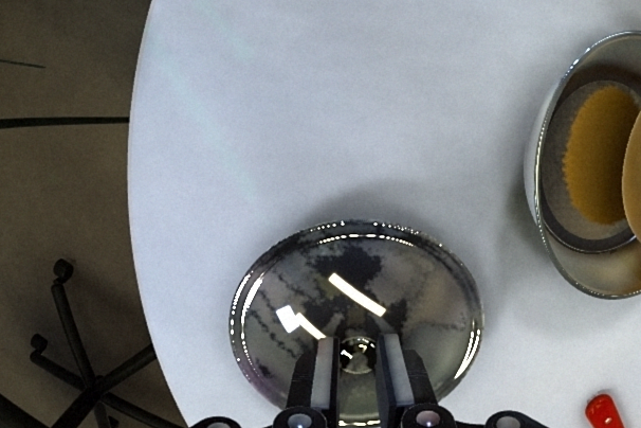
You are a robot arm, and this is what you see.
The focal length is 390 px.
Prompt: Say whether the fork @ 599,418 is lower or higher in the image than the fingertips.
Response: Lower.

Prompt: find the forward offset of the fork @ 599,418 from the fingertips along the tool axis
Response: Approximately 0.6 inches.

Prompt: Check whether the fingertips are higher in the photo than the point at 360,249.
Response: No.

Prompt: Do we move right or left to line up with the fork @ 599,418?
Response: Right.

